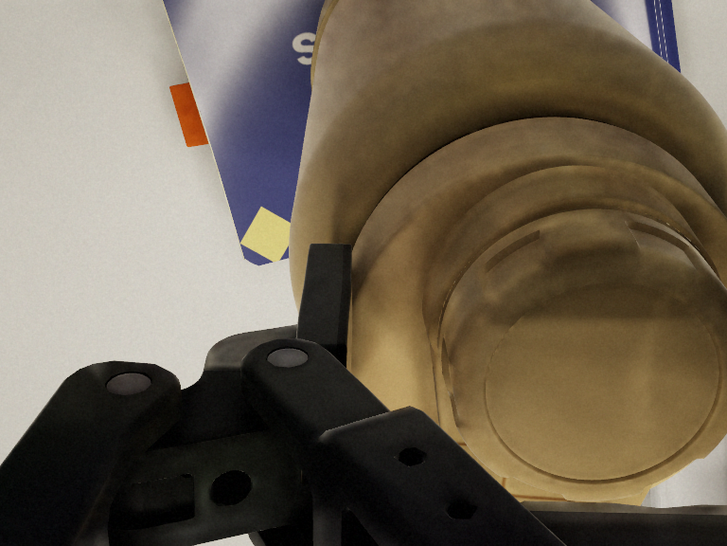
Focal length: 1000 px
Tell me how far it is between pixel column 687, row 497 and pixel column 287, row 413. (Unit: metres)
about 0.289 metres
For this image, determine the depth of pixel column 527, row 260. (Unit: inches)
about 5.0 inches
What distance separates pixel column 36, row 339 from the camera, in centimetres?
about 47.4 centimetres
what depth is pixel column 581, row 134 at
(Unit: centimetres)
about 15.5 centimetres
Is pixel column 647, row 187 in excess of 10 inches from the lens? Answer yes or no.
no
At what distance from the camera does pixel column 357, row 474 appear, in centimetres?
about 9.4 centimetres
